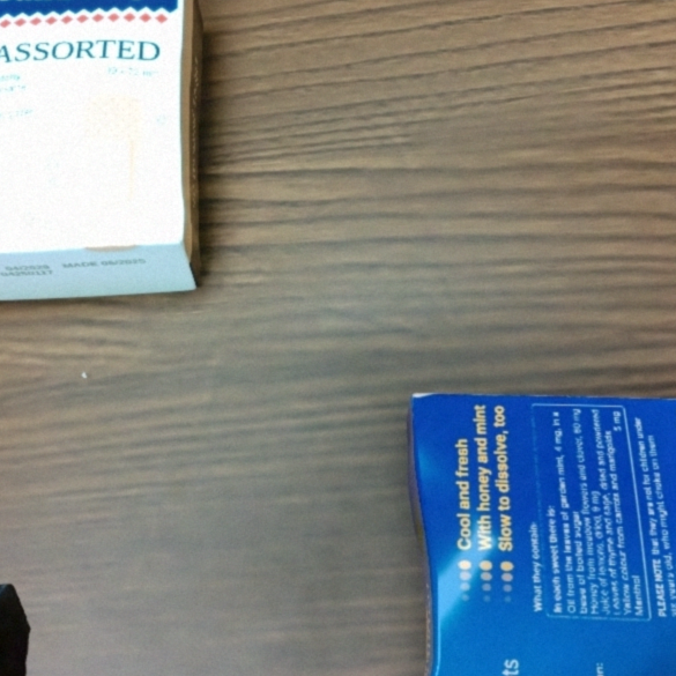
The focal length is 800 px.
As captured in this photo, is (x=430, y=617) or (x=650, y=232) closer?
(x=430, y=617)

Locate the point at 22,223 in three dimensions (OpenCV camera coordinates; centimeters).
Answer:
(-9.0, -3.3, 22.7)

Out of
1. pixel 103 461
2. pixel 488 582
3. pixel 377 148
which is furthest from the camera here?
pixel 377 148

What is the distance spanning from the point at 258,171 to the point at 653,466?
0.513 feet

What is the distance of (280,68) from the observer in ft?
0.94

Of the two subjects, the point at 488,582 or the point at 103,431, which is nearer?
the point at 488,582

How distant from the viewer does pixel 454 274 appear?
10.00 inches

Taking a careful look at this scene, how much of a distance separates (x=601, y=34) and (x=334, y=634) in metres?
0.22

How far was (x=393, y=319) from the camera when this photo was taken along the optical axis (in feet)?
0.82

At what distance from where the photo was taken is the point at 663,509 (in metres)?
0.19

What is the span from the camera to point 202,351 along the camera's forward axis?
249 millimetres

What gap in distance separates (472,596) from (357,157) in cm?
15.1

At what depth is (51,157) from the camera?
23.1cm

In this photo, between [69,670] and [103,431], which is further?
[103,431]

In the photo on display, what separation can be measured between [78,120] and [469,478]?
0.15 meters

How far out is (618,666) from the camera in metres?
0.18

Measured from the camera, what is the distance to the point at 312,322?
0.25 m

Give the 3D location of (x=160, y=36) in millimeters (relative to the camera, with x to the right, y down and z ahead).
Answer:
(-56, -94, 248)

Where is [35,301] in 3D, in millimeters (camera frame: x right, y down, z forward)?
(-99, -12, 259)

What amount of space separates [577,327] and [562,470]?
0.201ft

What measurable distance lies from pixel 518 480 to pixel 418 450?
0.03 meters

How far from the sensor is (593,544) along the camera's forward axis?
0.626ft

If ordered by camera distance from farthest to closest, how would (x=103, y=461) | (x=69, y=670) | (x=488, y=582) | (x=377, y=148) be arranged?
(x=377, y=148) > (x=103, y=461) > (x=69, y=670) > (x=488, y=582)
